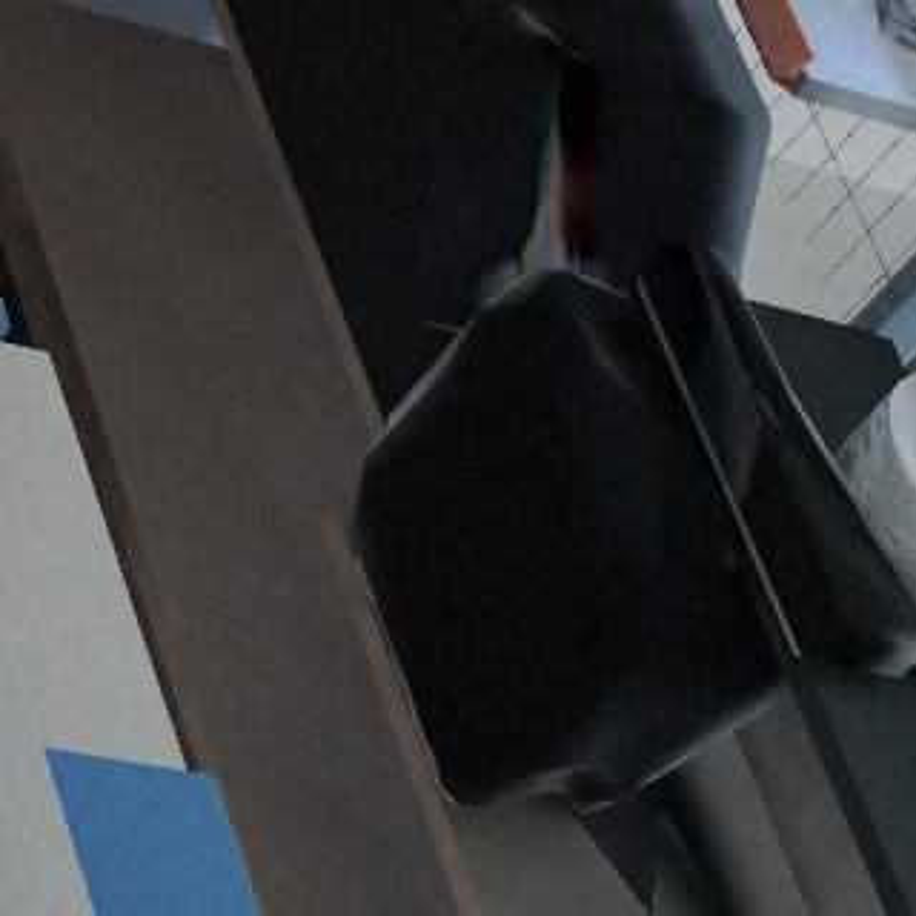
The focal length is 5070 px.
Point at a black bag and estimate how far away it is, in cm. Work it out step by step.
Pixel: (548, 476)
Edges: (461, 329), (639, 786)
Span in the image = sqrt((639 - 461)^2 + (786 - 329)^2) = 490 px
Physical span ≈ 43.0 cm
Depth = focal length * physical span / span in the image = 5070 * 43.0 / 490 = 444.9 cm
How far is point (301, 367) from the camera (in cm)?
515.9
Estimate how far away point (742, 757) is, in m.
4.759
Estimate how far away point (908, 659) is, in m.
4.276
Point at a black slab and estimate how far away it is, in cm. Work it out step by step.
Pixel: (802, 485)
Edges: (724, 490), (818, 437)
Span in the image = sqrt((818 - 724)^2 + (490 - 437)^2) = 108 px
Physical span ≈ 9.5 cm
Depth = focal length * physical span / span in the image = 5070 * 9.5 / 108 = 446.0 cm
